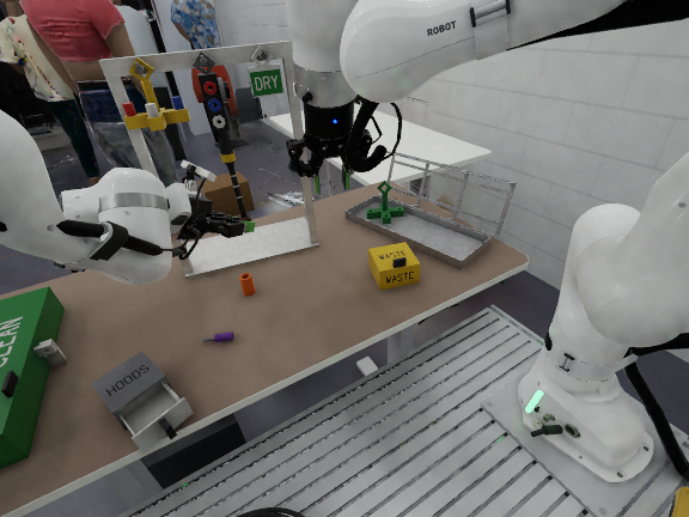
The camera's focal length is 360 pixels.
**Question:** Find the distance between the sign @ (258, 79) and the camera.
**Answer:** Around 69.7 cm

**Question:** The sign @ (258, 79) is how far from the yellow box @ (398, 265)?
**Answer:** Around 46.1 cm

**Question:** Is the stand @ (203, 261) less than 60 cm out from the lens? Yes or no?
**Answer:** No

**Question:** is the camera less than 120 cm away from the yellow box @ (398, 265)
Yes or no?
**Answer:** Yes

**Question:** Camera-wise, the grey container @ (459, 244) or point (272, 341), which is closer?
**Answer:** Point (272, 341)

**Question:** Tell me the distance between the camera and the grey box @ (134, 381).
**Answer:** Around 59.2 cm

**Question:** Say whether point (376, 163) is located less than 81 cm from the camera that shot this. Yes or no?
**Answer:** Yes

